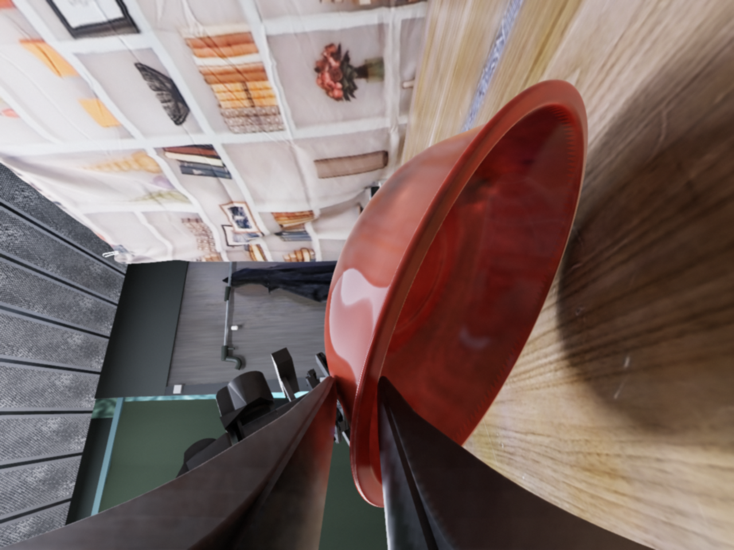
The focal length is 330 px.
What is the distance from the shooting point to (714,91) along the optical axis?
0.350 ft

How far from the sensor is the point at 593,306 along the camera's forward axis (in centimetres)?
16.5

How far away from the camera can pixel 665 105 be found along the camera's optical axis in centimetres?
12.3

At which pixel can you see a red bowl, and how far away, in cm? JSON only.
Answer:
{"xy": [475, 240], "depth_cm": 19.0}

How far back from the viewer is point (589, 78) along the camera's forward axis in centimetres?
16.1

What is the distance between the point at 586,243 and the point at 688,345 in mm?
65

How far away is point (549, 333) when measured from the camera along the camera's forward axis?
0.665 ft

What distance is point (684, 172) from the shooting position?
117 millimetres

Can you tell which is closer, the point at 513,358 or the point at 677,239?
the point at 677,239

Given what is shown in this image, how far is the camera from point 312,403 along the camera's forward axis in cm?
7.6

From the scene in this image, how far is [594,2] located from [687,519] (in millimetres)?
224

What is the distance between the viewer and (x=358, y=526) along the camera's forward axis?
1619 millimetres

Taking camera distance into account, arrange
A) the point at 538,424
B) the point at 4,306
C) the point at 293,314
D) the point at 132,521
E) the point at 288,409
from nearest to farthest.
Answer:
1. the point at 132,521
2. the point at 538,424
3. the point at 288,409
4. the point at 4,306
5. the point at 293,314

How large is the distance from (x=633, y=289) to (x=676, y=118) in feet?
0.22

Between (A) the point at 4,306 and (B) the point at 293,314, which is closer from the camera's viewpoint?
(A) the point at 4,306

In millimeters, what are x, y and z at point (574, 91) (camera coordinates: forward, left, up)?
(103, -65, 58)

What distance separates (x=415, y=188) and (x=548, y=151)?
8.7cm

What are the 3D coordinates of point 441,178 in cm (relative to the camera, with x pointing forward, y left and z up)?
(7.9, -1.8, 2.3)
